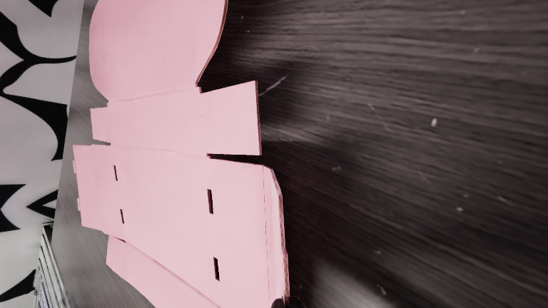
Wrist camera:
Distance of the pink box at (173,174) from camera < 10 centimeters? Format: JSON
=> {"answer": false}
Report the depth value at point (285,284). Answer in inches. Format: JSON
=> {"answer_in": 3.0}
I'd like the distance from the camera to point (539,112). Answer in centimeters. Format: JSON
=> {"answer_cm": 7.3}
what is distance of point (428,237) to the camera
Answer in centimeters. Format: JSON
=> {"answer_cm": 8.9}
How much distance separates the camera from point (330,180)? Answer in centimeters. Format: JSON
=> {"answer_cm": 11.4}
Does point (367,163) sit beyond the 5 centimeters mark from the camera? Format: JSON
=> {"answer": true}
